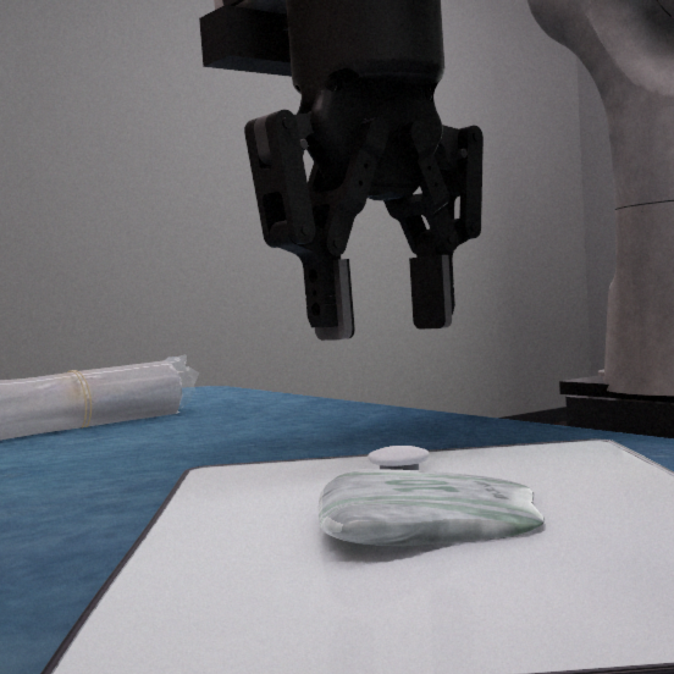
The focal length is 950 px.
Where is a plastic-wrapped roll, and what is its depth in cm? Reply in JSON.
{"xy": [127, 398], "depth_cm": 74.6}
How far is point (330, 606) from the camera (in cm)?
27.2
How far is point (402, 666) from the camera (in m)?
0.23
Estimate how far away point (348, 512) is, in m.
0.32
